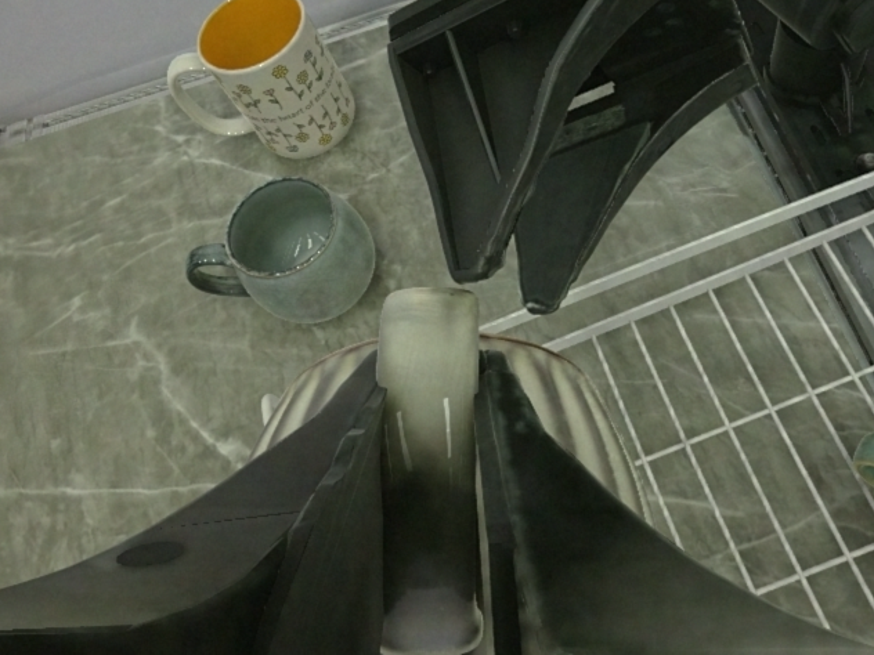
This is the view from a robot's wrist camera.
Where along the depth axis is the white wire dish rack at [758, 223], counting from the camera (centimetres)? 42.5 centimeters or so.
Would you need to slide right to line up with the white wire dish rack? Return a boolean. true
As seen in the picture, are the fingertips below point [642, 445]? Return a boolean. False.
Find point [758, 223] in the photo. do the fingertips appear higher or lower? In the photo, the fingertips appear lower than point [758, 223].
